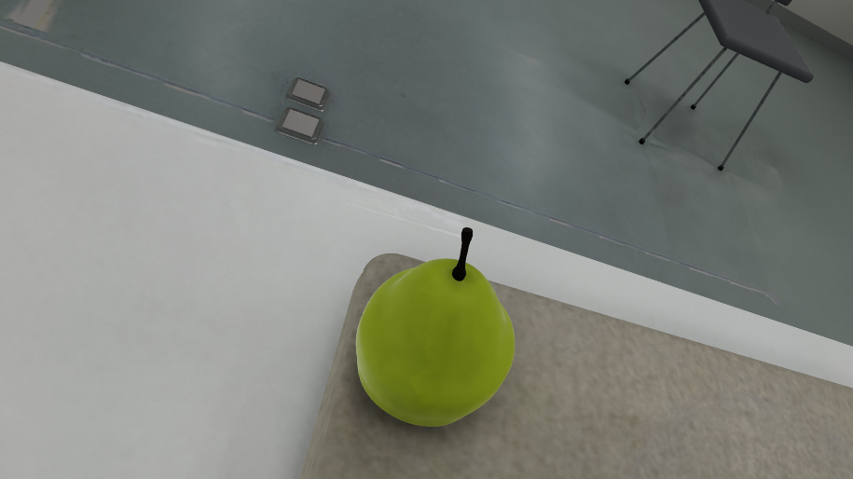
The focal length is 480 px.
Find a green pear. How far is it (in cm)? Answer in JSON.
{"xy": [420, 336], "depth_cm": 18.2}
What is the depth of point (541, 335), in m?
0.282
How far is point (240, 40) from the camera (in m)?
1.472
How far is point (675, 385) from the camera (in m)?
0.301
